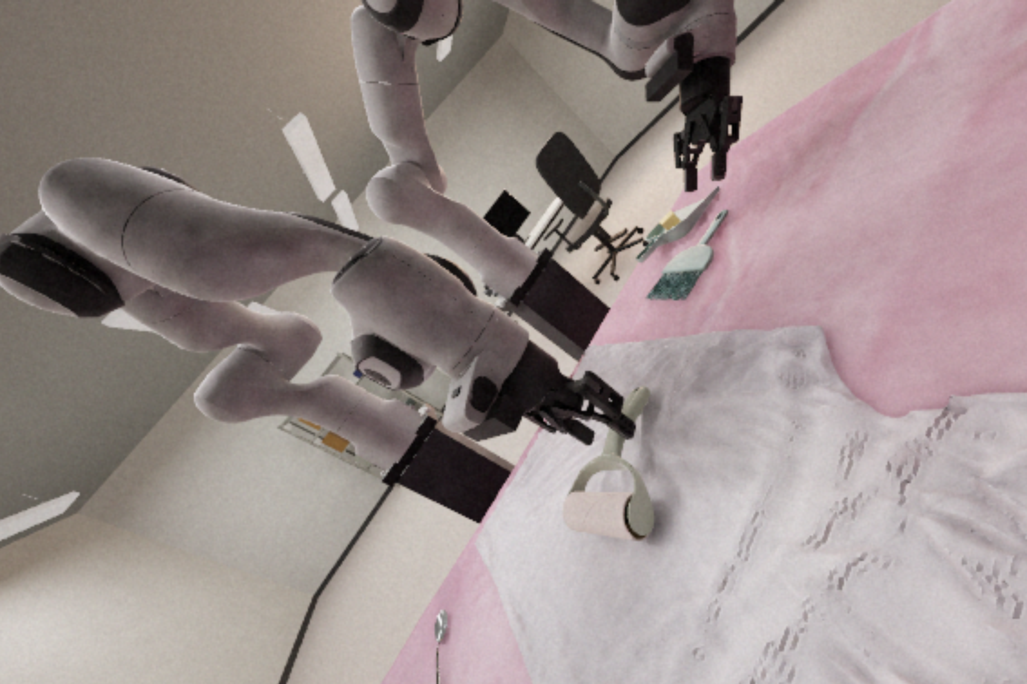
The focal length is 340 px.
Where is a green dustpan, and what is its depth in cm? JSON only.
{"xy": [663, 237], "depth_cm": 72.2}
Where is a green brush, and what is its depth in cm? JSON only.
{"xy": [680, 266], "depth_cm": 61.6}
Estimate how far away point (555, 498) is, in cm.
51.1
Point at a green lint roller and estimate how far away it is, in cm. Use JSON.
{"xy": [633, 523], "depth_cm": 32.8}
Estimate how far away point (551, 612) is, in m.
0.389
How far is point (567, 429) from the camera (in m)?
0.447
